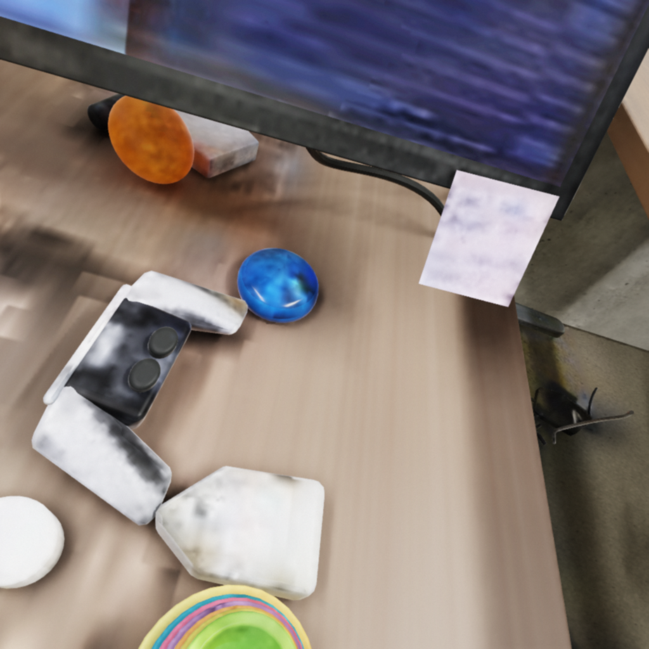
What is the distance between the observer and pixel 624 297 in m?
1.515

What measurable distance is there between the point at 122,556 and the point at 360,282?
294 millimetres

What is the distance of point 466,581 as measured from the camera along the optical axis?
0.319 meters

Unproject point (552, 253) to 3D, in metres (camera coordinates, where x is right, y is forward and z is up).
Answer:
(0.682, 1.419, 0.211)

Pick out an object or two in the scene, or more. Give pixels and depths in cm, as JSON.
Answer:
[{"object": "white pentagonal block", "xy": [231, 540], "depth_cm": 26.2}, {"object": "orange rounded disc", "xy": [147, 126], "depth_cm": 39.7}]

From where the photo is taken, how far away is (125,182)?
0.441 meters

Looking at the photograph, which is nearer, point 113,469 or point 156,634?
point 156,634

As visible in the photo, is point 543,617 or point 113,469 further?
point 543,617

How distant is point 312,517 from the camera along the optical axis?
0.282 metres

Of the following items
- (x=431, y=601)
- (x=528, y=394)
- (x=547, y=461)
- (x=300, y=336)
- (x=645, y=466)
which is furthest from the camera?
(x=645, y=466)

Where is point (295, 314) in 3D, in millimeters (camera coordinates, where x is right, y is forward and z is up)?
(-24, 388, 9)

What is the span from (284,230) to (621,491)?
4.355 ft

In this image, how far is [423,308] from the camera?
459mm

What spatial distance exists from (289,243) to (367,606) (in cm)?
30.7

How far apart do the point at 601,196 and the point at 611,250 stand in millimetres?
208

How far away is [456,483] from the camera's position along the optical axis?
0.360 m

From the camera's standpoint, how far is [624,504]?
50.83 inches

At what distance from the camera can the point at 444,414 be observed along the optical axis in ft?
1.291
